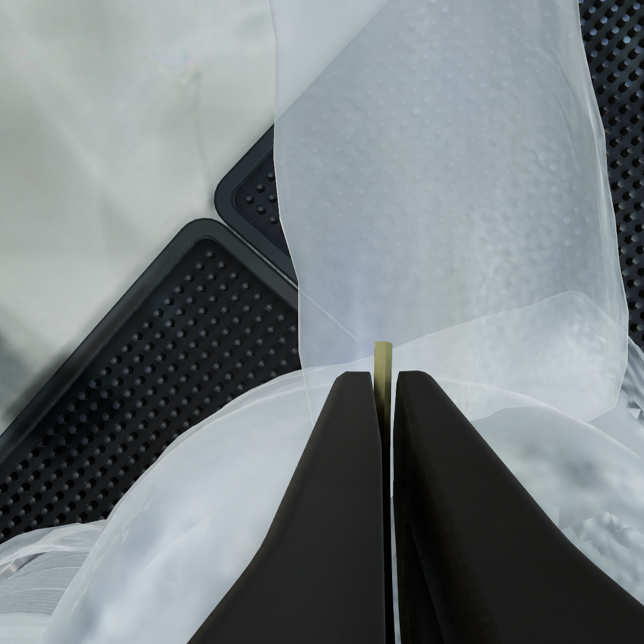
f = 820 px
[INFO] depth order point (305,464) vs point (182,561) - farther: point (182,561)
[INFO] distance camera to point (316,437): 6.7 cm
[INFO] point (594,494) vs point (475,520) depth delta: 4.1 cm
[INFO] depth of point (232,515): 9.2 cm
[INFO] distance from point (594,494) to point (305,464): 4.7 cm
